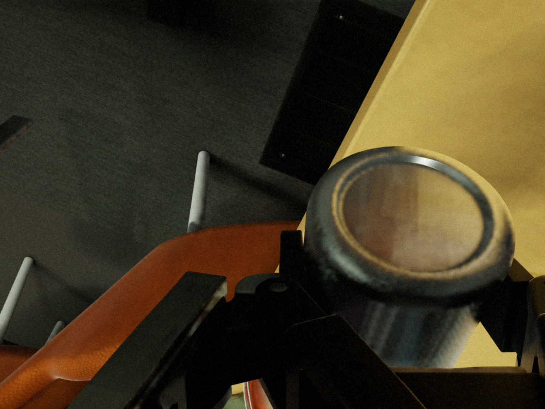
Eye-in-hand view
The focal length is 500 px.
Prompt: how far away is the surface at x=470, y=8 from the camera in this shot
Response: 22.9 centimetres.

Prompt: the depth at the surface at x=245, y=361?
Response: 12.0 centimetres.

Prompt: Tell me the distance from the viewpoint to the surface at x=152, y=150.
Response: 126.6 centimetres.

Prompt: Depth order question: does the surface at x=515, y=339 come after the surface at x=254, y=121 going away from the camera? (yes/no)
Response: No.

